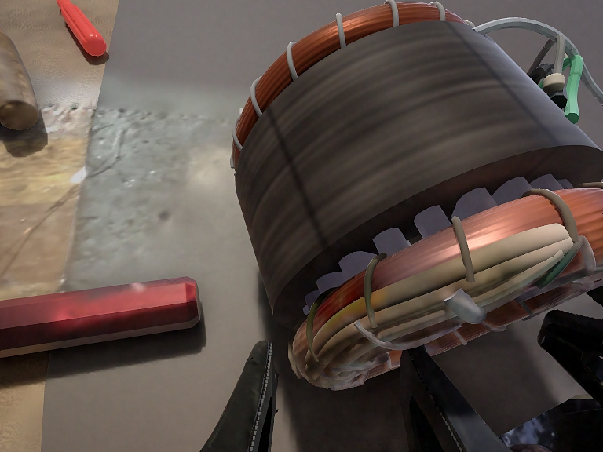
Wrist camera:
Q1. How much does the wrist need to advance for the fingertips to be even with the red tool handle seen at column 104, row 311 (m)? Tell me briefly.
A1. 0.026 m forward.

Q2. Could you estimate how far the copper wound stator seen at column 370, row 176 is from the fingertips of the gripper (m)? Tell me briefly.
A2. Something like 0.056 m.

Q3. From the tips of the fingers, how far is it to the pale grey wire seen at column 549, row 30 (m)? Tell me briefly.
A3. 0.115 m from the fingertips.

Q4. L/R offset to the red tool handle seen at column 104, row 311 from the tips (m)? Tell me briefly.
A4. About 0.084 m left.

